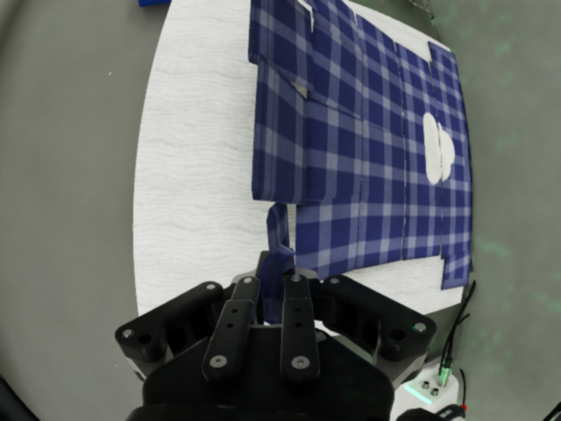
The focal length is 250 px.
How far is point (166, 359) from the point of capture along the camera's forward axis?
82 millimetres

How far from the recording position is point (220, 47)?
0.234 m

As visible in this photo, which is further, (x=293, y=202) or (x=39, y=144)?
(x=39, y=144)

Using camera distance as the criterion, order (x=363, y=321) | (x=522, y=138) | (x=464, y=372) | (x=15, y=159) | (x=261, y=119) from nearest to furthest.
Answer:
(x=363, y=321) < (x=261, y=119) < (x=15, y=159) < (x=522, y=138) < (x=464, y=372)

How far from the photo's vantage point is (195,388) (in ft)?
0.205

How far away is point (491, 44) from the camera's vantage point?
1.040 ft

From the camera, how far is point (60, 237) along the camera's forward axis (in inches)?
10.52

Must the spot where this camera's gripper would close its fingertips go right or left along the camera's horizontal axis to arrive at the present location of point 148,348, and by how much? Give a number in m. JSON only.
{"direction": "left", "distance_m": 0.048}

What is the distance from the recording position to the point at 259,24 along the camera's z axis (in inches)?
5.21

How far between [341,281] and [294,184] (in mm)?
78

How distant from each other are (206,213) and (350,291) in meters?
0.167

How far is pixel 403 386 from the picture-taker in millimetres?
390

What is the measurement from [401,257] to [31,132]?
57.8cm

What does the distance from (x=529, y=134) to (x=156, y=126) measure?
59.8cm

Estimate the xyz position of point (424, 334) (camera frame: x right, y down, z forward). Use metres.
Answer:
(0.051, 0.043, 0.071)

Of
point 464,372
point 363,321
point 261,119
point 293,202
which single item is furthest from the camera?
point 464,372

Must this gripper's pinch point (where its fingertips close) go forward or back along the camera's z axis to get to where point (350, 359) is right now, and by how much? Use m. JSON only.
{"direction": "back", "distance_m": 0.097}

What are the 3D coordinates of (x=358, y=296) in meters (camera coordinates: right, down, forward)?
(0.033, 0.037, 0.100)

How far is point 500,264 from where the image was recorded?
38.4 centimetres

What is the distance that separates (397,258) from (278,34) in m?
0.266

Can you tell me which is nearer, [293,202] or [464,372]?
[293,202]

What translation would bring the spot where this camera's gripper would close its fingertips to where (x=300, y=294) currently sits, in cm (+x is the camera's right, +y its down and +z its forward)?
(1.0, 0.2, -6.0)

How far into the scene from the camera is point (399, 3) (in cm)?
42.1

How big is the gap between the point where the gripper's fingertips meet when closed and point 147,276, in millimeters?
141

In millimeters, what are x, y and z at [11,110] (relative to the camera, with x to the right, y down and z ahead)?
(-460, -172, 229)

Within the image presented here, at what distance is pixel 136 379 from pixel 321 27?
1.708 feet

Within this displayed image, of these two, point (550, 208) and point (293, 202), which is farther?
point (550, 208)
